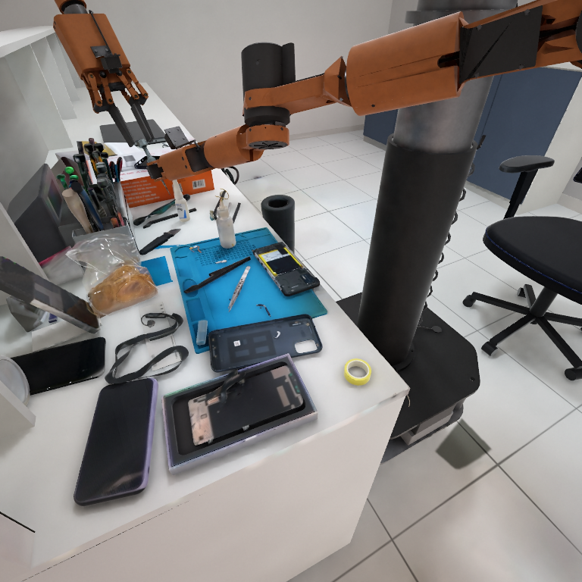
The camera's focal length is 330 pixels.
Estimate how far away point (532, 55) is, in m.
0.244
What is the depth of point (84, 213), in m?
0.586
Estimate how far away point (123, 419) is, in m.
0.409
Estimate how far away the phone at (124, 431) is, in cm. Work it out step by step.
Actual size ≈ 14.5 cm
Edge pixels: (107, 501), (138, 379)
Size in pixels = √((138 − 107)² + (501 − 379)²) = 126 px
Depth = focal length × actual size / size in pixels = 330 × 14.5 / 126 = 38.0 cm
